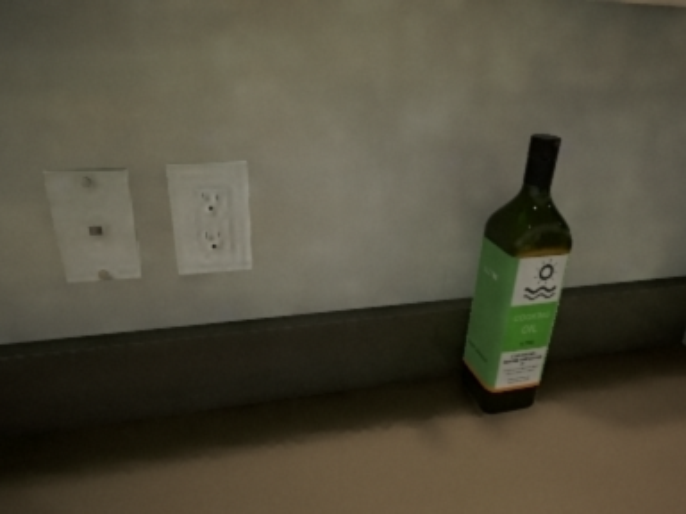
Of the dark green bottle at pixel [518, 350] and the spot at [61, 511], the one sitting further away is the dark green bottle at pixel [518, 350].
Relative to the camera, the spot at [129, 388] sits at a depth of 566 millimeters.
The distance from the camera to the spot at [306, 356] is 605 millimeters.
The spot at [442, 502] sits 491 millimeters from the camera.
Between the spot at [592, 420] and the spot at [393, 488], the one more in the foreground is the spot at [393, 488].
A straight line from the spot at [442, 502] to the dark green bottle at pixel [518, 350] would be 183 millimeters long.
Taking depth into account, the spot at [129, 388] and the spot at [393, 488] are 304 millimeters apart.
